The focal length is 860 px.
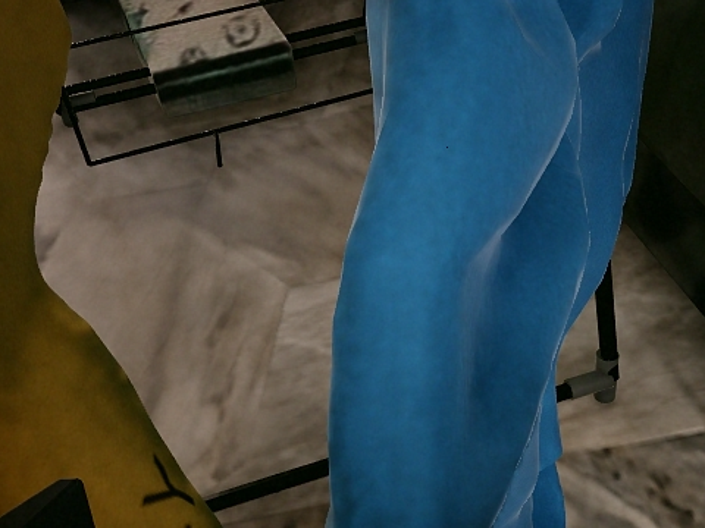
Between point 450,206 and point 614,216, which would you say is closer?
point 450,206

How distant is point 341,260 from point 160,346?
26.7 centimetres

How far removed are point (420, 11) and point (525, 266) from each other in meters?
0.052

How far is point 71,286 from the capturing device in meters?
1.183

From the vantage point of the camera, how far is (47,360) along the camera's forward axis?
27.6 centimetres

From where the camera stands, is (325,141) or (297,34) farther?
(297,34)

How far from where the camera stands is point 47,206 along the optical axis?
1.312 m

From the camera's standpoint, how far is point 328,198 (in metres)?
1.276

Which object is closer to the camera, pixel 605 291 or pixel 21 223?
pixel 21 223

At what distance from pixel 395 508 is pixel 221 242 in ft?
3.747

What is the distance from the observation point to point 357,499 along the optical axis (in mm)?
102

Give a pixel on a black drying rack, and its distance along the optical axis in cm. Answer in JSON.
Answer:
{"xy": [91, 101], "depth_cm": 143.6}

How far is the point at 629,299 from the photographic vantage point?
1091 mm

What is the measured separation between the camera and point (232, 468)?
37.73 inches

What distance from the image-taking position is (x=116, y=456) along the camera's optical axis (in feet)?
0.991

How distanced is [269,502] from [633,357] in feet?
1.512

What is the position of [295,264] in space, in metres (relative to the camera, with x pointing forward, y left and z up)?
(1.182, 0.077, -0.001)

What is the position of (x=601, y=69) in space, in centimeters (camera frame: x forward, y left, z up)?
(36.1, -10.5, 8.2)
